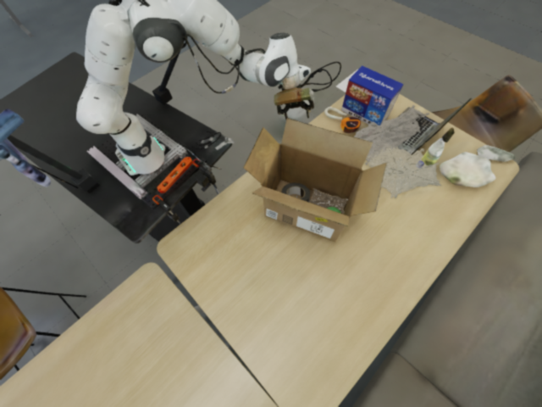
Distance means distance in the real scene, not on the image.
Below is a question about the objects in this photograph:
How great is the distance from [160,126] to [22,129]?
2.283ft

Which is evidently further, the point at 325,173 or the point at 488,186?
the point at 488,186

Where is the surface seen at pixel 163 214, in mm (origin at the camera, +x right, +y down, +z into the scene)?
(-439, 46, 1122)

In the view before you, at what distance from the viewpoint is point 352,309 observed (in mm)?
1052

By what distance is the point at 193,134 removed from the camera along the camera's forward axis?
130.8 cm

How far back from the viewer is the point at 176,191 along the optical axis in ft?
3.838

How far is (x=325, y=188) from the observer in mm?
1234

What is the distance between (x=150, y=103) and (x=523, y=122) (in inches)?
80.74

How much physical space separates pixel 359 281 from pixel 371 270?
0.228 ft

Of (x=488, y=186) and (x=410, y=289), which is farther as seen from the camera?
(x=488, y=186)

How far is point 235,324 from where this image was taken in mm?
1039

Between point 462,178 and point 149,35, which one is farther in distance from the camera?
point 462,178

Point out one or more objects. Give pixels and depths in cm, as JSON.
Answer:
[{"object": "white bag", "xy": [474, 166], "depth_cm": 125.6}, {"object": "seat", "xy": [15, 340], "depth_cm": 125.7}, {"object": "brown box", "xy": [316, 161], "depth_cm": 109.3}, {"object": "translucent plastic packing", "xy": [400, 160], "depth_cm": 133.4}]

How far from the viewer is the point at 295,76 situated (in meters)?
1.006

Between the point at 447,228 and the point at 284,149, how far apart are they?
78.2 centimetres

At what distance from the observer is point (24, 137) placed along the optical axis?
133.3 cm

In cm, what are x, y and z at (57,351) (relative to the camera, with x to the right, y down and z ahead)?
(-78.4, 54.2, 101.2)

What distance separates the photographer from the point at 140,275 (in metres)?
1.134
